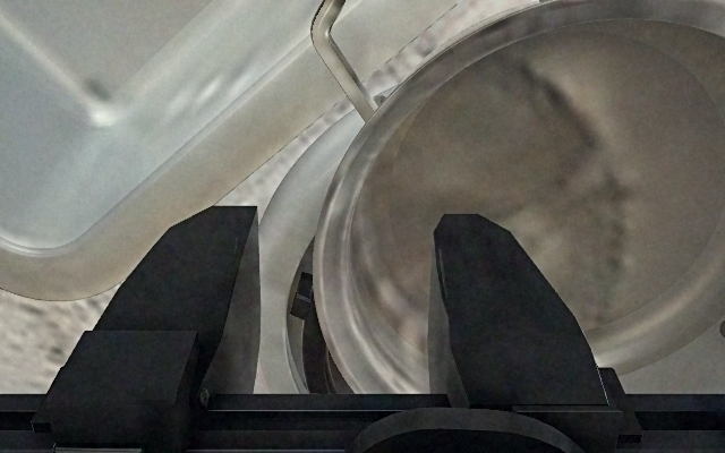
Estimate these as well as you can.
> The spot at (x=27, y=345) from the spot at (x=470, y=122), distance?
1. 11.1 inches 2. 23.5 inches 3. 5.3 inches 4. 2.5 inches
3
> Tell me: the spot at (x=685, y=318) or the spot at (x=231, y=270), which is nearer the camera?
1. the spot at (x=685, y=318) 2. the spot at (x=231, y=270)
2
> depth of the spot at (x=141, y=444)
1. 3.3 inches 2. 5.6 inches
1
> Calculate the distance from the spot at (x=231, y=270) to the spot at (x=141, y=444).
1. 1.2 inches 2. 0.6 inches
1
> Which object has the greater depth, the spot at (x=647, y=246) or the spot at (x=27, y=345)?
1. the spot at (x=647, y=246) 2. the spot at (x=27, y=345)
2
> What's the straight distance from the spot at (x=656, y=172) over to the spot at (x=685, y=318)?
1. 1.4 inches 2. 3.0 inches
1
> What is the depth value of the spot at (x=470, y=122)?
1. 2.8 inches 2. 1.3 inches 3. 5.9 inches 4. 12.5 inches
3
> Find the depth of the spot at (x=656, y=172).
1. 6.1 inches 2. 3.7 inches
1
